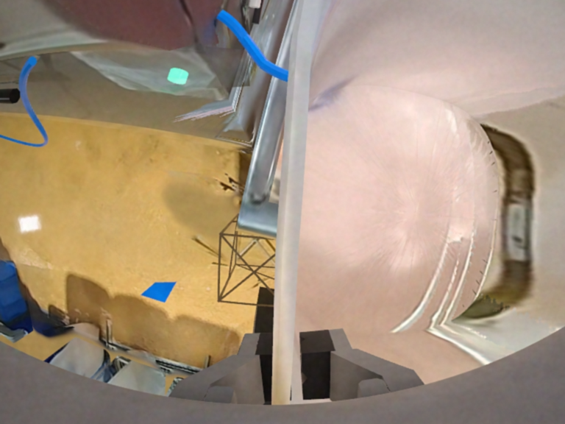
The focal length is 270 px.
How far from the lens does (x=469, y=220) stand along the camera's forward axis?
0.25m

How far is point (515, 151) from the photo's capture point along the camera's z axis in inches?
8.42

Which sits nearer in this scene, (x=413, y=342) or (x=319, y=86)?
(x=319, y=86)

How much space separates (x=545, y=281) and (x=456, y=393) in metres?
0.28

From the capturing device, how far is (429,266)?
0.25m

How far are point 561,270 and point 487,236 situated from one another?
0.11 m

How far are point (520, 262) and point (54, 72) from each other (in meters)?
0.70

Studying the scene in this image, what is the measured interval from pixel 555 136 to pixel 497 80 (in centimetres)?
8.3

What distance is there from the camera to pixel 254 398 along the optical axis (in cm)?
6.2

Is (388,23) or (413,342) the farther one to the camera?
(413,342)

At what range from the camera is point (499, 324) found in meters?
0.20

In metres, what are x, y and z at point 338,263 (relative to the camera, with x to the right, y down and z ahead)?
(0.052, 0.047, 0.241)

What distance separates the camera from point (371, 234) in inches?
9.52

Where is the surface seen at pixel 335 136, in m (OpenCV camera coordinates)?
(0.049, -0.069, 0.235)

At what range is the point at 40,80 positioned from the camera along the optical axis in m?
0.33

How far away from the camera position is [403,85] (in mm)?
226

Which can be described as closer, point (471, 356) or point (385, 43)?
point (385, 43)

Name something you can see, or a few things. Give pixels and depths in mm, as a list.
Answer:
- blue hose (25, 101): 291 mm
- wire stand (222, 235): 700 mm
